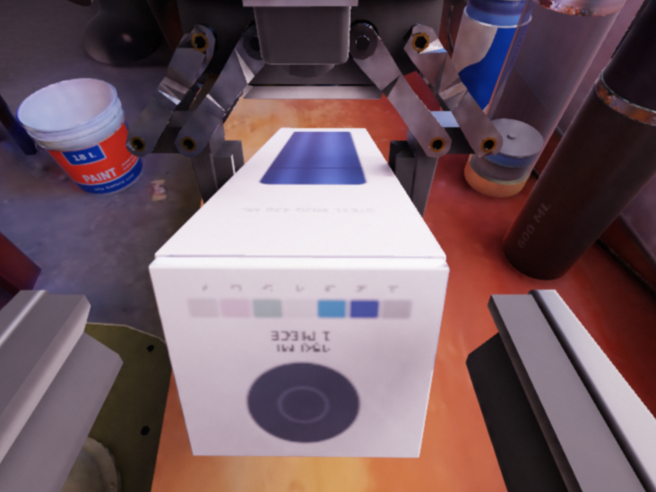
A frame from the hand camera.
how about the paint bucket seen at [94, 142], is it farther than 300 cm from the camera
no
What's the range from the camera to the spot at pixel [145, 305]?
110 cm
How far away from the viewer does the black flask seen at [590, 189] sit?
27 cm
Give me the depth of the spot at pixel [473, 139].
14 cm
